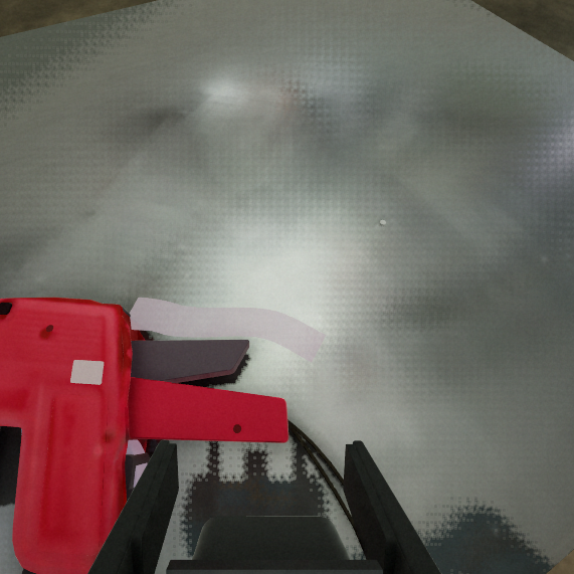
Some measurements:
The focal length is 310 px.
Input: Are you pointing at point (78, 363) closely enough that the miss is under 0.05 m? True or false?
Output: false
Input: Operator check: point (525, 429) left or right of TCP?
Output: right
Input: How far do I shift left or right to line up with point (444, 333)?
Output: 14.4 cm right
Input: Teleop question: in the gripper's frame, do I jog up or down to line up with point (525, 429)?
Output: down
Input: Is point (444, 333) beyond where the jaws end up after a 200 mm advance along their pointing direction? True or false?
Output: false
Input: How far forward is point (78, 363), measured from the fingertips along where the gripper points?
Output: 6.1 cm
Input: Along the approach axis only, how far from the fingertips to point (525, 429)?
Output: 7.5 cm
